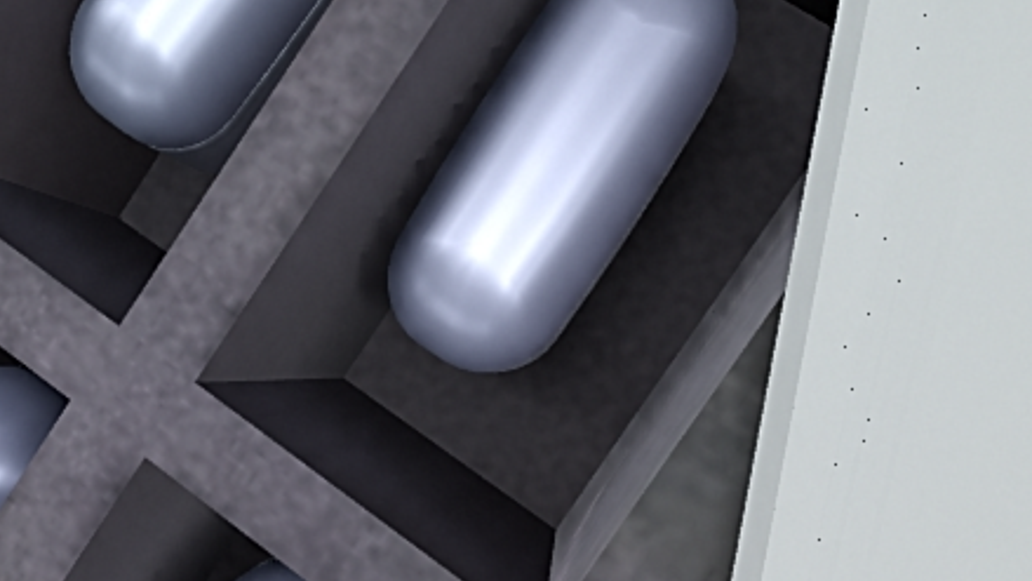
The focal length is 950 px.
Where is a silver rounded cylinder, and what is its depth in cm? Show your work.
Location: (621, 83)
Opposite edges: (482, 100), (646, 205)
Size in pixels = sqrt((646 - 482)^2 + (205 - 100)^2) = 195 px
Physical size ≈ 2.4 cm
Distance = focal length * physical size / size in pixels = 950 * 2.4 / 195 = 11.7 cm
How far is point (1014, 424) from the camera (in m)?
0.078
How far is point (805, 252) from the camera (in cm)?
8.3
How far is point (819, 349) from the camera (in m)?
0.081
